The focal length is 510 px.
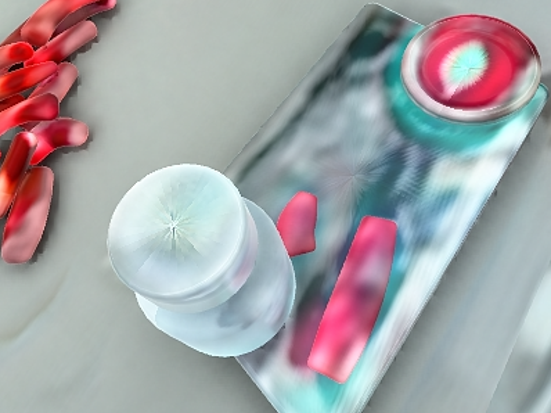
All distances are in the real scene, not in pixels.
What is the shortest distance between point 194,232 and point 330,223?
4.9 centimetres

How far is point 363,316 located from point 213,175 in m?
0.050

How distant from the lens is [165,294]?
3.25 inches

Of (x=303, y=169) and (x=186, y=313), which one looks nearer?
(x=186, y=313)

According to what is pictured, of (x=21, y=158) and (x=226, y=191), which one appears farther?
(x=21, y=158)

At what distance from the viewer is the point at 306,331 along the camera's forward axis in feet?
0.383

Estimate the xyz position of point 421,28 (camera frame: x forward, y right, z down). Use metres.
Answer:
(0.147, 0.043, -0.052)

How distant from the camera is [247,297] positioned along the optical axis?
95mm

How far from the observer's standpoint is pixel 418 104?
136 mm

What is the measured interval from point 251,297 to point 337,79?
7.6cm

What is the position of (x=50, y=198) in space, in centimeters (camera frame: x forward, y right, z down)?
(16.5, -7.2, -0.2)

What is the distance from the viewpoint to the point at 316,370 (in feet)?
0.370

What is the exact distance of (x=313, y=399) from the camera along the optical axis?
111 mm

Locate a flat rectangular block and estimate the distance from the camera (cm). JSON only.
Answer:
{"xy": [409, 142], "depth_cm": 13.3}

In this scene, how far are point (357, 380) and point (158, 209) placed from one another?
0.188ft

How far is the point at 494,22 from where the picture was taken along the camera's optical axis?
14.0cm

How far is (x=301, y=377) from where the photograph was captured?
113mm

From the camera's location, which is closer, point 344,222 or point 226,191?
point 226,191
